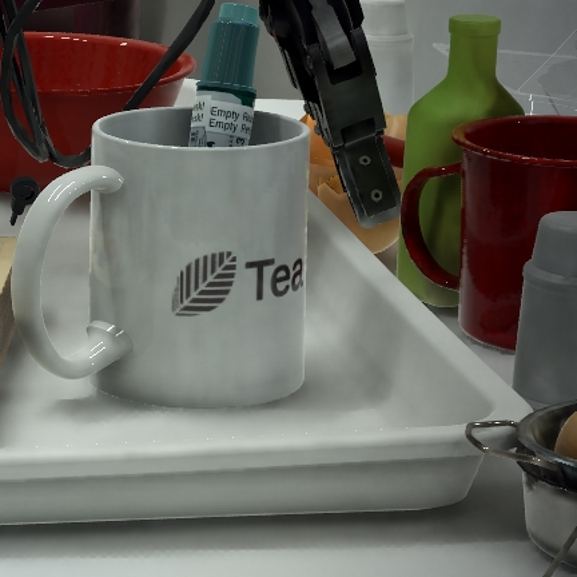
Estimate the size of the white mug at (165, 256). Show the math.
Actual size ≈ 10.9 cm
Edge pixels: (14, 253), (305, 260)
Size in pixels = √((305 − 14)² + (260 − 253)²) = 291 px
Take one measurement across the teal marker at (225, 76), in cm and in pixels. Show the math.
Actual size ≈ 2.0 cm
Edge pixels: (201, 73), (253, 80)
Size in pixels = √((253 − 201)² + (80 − 73)²) = 52 px
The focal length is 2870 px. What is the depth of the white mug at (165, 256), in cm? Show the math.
Distance from the camera = focal length × actual size / size in pixels = 2870 × 10.9 / 291 = 107.5 cm
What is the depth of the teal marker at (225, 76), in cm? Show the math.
Distance from the camera = focal length × actual size / size in pixels = 2870 × 2.0 / 52 = 110.4 cm
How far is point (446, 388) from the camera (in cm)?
100.0
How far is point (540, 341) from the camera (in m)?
1.046
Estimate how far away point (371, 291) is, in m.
1.113
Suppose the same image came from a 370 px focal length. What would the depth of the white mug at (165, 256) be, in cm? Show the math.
Distance from the camera = focal length × actual size / size in pixels = 370 × 10.9 / 291 = 13.9 cm
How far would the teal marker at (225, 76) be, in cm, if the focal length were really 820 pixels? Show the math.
Distance from the camera = focal length × actual size / size in pixels = 820 × 2.0 / 52 = 31.5 cm
